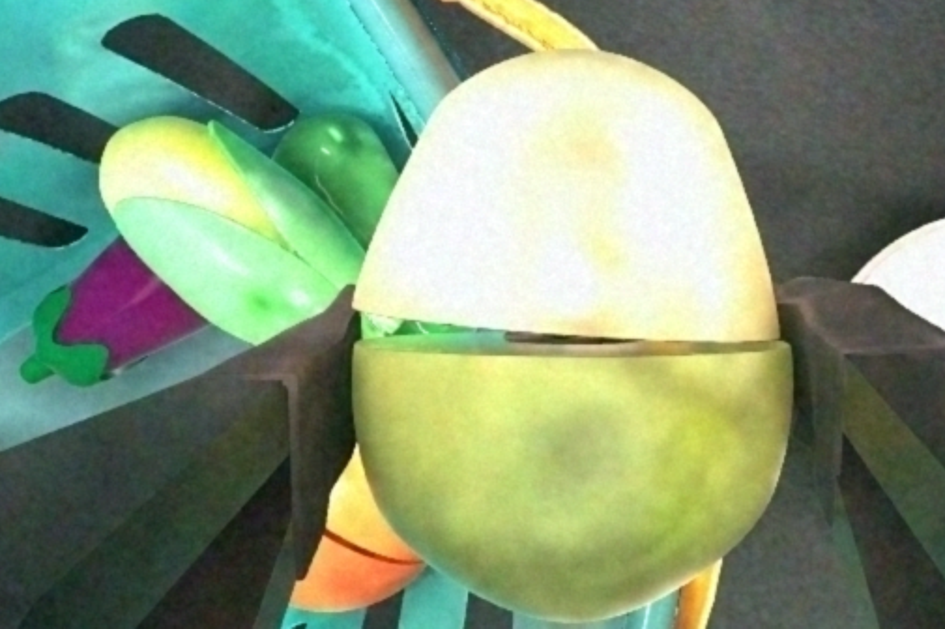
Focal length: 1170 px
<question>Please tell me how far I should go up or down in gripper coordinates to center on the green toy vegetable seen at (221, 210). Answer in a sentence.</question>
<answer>The gripper should go 4.3 cm down.</answer>
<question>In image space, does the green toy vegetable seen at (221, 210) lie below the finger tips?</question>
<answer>No.</answer>
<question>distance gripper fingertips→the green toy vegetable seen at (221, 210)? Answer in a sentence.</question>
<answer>That's about 14.4 cm.</answer>
